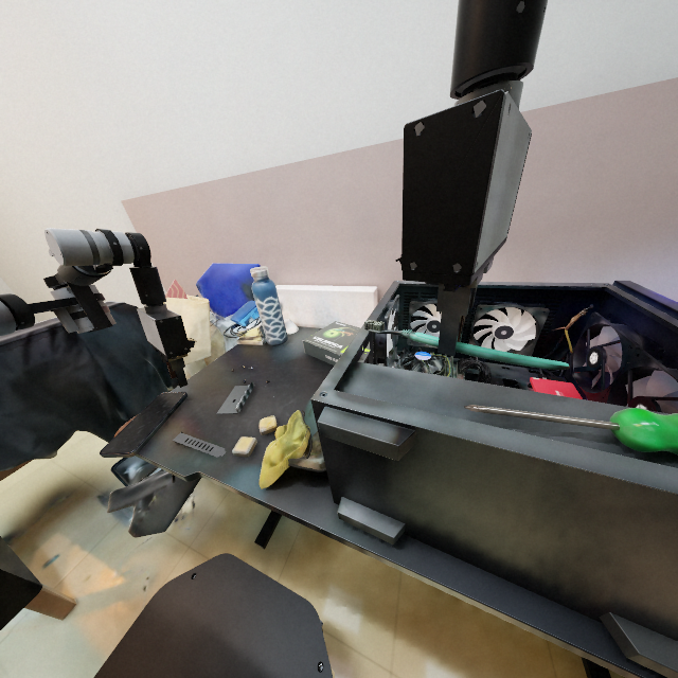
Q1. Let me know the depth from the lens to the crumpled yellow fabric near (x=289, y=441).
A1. 35.7 centimeters

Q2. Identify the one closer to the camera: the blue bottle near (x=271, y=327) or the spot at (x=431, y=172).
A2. the spot at (x=431, y=172)

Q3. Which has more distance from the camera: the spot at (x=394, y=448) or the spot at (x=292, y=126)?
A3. the spot at (x=292, y=126)

